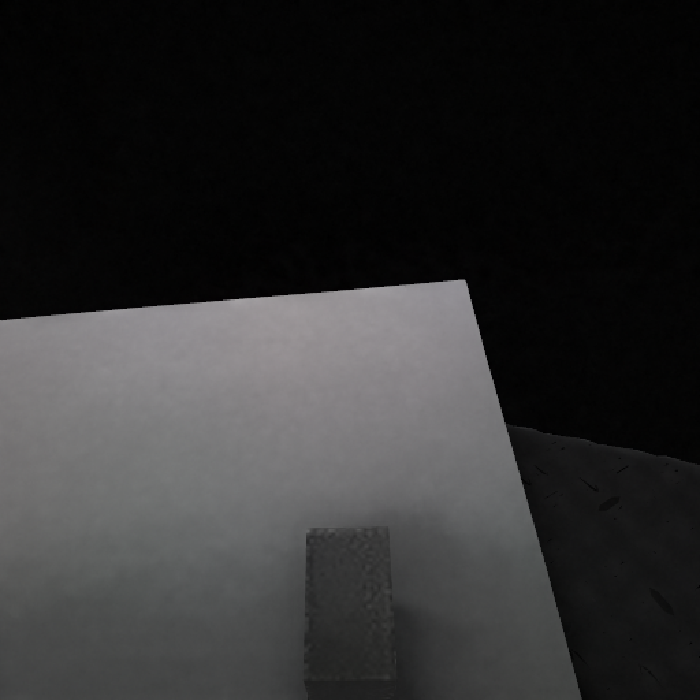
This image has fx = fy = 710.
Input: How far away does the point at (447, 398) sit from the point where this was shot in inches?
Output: 5.9 in
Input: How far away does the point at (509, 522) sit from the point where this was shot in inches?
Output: 5.2 in
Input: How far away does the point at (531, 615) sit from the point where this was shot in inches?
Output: 4.8 in
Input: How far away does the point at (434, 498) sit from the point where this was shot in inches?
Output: 5.4 in
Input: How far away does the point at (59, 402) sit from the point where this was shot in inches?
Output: 6.0 in
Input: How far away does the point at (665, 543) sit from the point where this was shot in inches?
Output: 5.3 in
